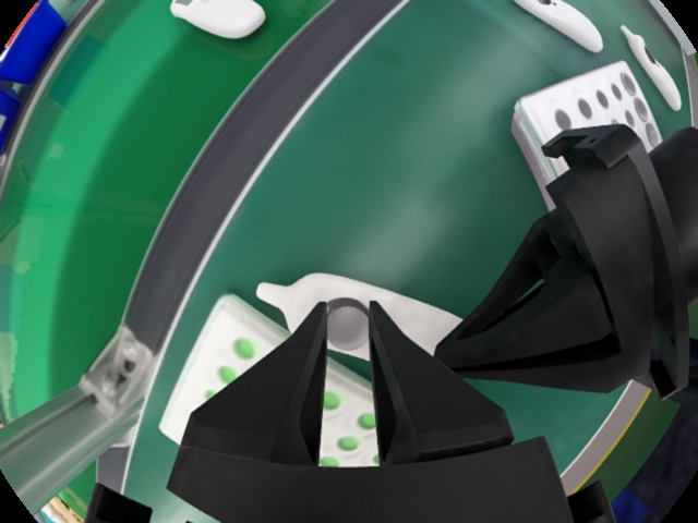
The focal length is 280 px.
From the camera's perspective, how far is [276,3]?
14.0 cm

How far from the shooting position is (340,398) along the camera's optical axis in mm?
140

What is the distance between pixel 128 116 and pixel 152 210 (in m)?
0.087

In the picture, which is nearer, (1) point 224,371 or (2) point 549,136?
(2) point 549,136

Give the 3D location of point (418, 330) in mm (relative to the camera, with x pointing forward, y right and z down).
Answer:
(124, 32, 32)

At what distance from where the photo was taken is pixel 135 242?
0.500 ft

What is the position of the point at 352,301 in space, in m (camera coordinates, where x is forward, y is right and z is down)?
(0.132, 0.002, 0.019)

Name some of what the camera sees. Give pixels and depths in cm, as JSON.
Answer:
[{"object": "post", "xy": [118, 392], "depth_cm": 13.0}, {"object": "white handheld gadget", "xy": [539, 11], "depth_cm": 12.0}, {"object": "round grey disc", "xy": [341, 319], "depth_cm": 11.7}]

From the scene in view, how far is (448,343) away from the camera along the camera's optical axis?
11.4 cm

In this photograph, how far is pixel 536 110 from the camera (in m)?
0.105

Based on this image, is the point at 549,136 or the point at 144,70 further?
the point at 144,70

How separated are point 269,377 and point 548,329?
76 millimetres

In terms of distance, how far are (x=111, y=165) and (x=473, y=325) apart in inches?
10.08

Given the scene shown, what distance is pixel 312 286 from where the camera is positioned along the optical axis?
12.3 cm

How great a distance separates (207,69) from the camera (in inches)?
5.68

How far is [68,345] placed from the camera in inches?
6.26

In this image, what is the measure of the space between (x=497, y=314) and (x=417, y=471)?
0.302ft
